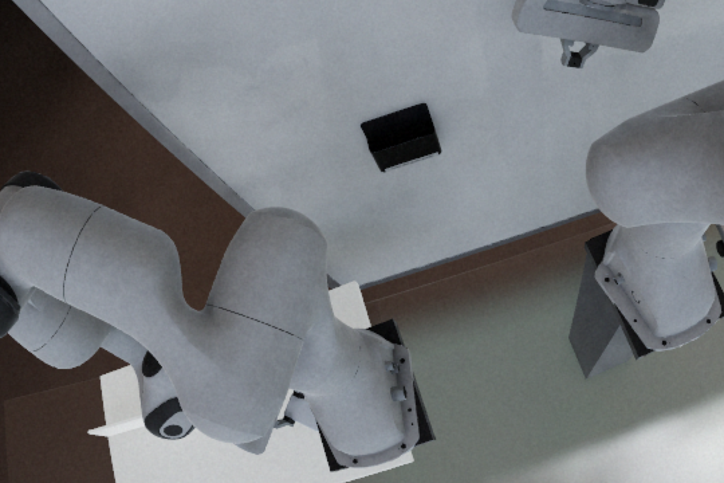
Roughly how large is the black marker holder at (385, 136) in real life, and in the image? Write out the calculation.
Actual size ≈ 13.1 cm
Opposite edges: (368, 149), (434, 127)
Size in pixels = √((434 − 368)² + (149 − 127)²) = 70 px
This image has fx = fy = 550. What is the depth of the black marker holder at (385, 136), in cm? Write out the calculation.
Depth = focal length × actual size ÷ size in pixels = 550 × 13.1 ÷ 70 = 102.9 cm
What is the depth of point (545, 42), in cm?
89.0
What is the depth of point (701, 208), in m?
0.440
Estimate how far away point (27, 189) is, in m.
0.460
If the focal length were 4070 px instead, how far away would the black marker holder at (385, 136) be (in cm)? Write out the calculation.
Depth = focal length × actual size ÷ size in pixels = 4070 × 13.1 ÷ 70 = 761.7 cm
